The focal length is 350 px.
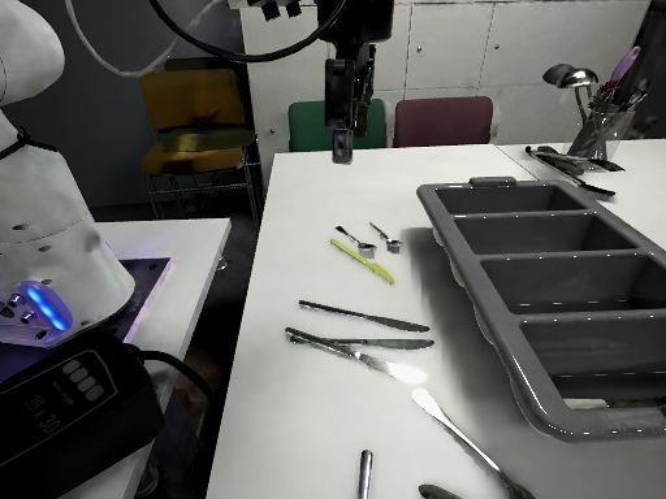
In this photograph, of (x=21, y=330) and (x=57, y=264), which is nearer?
(x=57, y=264)

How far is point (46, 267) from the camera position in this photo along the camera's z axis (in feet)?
1.45

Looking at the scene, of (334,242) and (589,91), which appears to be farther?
(589,91)

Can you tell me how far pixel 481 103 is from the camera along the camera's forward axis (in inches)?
64.34

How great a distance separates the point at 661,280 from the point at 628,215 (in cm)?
39.4

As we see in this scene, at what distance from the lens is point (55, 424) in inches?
13.35

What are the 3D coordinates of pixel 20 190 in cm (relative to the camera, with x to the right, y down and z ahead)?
(-35.0, -6.6, 39.2)

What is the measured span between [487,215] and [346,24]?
0.43 m

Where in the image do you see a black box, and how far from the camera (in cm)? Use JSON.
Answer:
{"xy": [107, 408], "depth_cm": 35.0}

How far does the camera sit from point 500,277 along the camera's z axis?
53.7 centimetres

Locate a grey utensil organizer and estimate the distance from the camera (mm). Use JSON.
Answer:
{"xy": [507, 248], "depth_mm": 654}

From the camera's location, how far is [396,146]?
66.05 inches

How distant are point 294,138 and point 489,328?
145.0 centimetres

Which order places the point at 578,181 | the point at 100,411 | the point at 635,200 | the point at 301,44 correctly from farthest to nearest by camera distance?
the point at 578,181 → the point at 635,200 → the point at 100,411 → the point at 301,44

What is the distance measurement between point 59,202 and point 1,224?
0.196 feet

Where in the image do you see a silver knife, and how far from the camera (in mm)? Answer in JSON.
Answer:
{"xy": [398, 324], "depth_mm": 551}

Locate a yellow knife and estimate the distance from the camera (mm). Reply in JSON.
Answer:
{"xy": [381, 273], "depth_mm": 651}

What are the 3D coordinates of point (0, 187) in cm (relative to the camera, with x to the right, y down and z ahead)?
(-36.1, -6.7, 38.1)

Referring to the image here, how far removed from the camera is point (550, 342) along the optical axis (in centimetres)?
43.8

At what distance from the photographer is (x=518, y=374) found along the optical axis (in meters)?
0.36

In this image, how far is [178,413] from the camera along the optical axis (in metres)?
0.74
